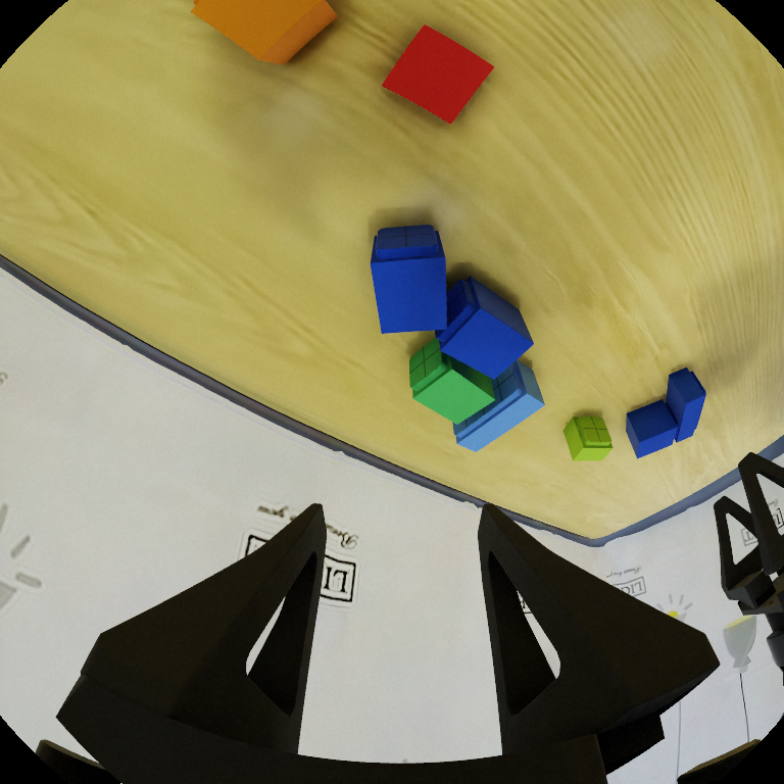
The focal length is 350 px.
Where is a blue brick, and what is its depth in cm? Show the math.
Position in the image: (398, 274)
Edges: (372, 281), (446, 276)
Size in pixels = sqrt((446 - 372)^2 + (281 - 276)^2) = 74 px
Actual size ≈ 3.2 cm
Depth = focal length * actual size / size in pixels = 350 * 3.2 / 74 = 15.1 cm
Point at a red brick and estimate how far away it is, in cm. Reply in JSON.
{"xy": [436, 87], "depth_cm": 9.7}
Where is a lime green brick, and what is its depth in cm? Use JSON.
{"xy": [582, 432], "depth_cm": 25.1}
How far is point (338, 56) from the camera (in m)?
0.096
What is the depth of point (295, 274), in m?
0.177
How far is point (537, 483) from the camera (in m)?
0.351
